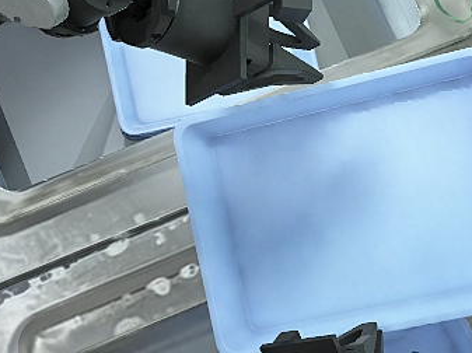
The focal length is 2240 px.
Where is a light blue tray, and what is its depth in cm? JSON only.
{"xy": [419, 238], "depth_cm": 177.0}
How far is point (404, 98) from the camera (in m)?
1.77
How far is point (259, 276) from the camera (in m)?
1.83
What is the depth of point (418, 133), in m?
1.77
